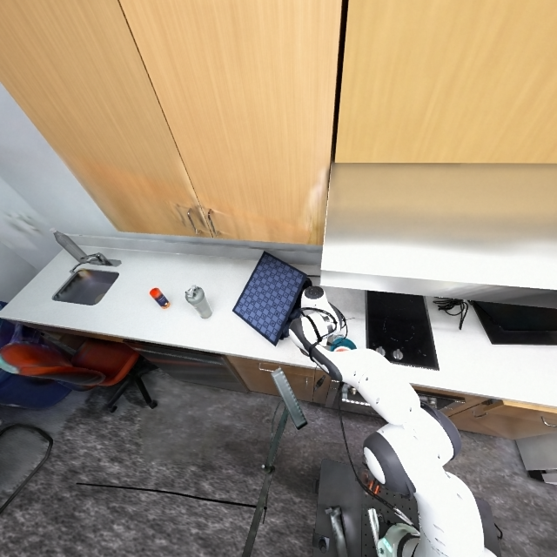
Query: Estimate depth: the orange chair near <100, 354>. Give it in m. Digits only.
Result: 1.63
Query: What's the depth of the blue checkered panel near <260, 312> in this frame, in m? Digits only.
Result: 1.28
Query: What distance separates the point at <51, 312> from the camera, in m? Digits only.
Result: 1.46
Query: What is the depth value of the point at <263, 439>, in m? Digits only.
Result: 1.71
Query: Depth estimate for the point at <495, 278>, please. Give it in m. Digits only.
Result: 0.57
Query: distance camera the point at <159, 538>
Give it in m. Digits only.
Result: 1.45
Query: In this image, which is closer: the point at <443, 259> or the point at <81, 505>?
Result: point at <443, 259>
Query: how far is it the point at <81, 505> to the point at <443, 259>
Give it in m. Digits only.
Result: 2.45
